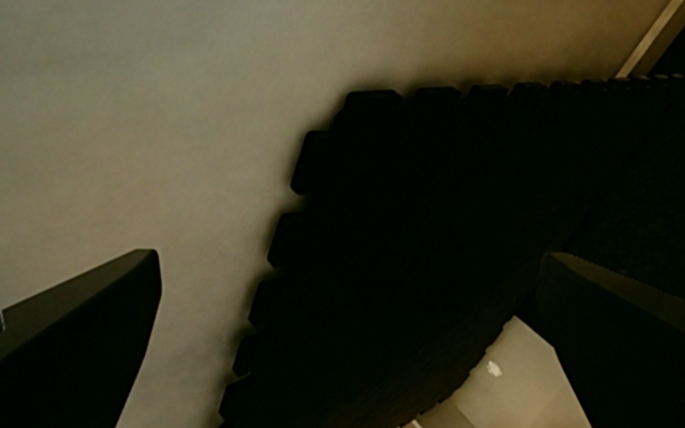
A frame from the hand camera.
closer to viewer the black mat @ 458,248 vs the point at 372,408: the black mat @ 458,248
camera range to the point at 645,398: 0.083 m
depth of the point at 45,93: 0.172 m
